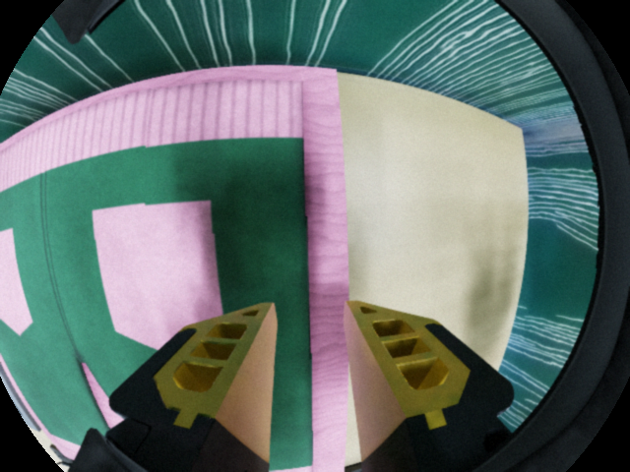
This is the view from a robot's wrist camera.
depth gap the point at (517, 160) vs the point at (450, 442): 9 inches
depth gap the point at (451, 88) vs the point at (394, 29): 3 inches
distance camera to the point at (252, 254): 4 inches
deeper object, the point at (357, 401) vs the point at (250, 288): the point at (250, 288)
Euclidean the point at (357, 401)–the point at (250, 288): 3 inches
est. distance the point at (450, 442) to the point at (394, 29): 8 inches
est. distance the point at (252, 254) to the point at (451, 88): 11 inches
